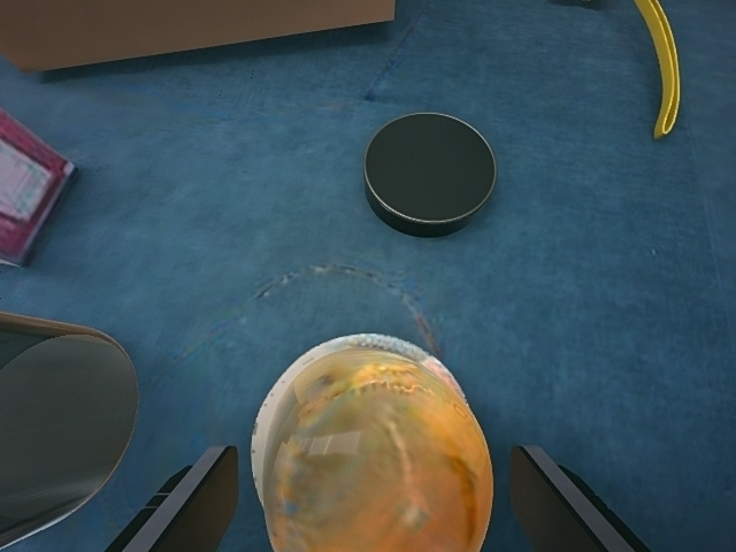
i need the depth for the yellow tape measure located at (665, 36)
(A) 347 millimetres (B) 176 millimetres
B

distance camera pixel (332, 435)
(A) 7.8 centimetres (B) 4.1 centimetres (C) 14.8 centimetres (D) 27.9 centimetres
A

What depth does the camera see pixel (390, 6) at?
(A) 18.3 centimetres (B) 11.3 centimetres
A

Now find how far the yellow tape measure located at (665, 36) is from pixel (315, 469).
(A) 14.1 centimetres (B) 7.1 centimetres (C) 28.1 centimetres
C

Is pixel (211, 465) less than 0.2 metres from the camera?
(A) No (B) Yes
B

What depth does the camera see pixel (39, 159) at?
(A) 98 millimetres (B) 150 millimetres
B

